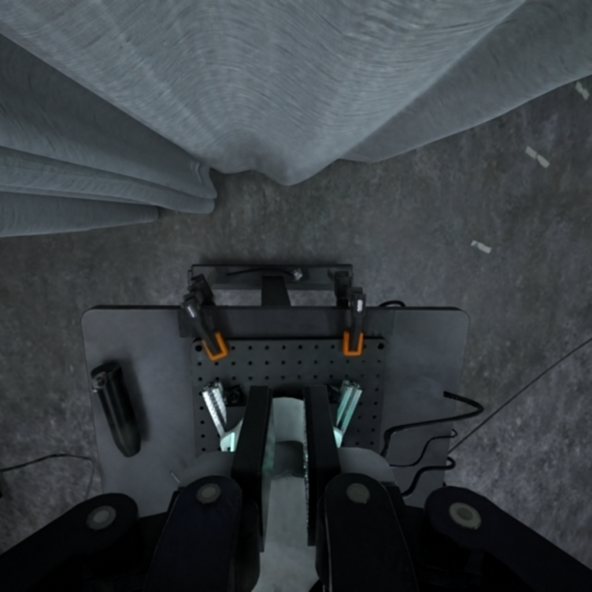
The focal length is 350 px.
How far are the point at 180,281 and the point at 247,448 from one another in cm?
135.9

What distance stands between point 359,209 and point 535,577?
1377 millimetres

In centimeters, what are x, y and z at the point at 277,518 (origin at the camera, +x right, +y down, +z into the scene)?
(-1.9, 22.0, 34.3)

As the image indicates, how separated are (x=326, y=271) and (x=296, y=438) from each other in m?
0.892

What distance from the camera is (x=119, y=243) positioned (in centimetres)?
130.1

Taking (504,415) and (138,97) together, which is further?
(504,415)

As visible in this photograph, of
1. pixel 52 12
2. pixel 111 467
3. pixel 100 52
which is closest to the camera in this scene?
pixel 52 12

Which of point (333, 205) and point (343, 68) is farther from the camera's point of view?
point (333, 205)

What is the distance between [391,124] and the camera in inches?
30.13

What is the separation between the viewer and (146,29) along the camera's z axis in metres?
0.243

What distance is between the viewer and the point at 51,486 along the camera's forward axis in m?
1.550

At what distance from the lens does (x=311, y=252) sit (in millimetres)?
1383

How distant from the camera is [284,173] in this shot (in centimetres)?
91.4

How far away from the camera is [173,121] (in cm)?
43.3

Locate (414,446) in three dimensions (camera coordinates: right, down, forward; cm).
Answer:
(21.2, 26.9, 62.1)

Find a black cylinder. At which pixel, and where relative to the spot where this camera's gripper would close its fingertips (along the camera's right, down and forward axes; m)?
(102,380), offset (-0.266, 0.079, 0.370)

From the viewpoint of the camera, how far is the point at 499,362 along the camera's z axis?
1.609m

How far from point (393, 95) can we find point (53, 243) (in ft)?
4.513
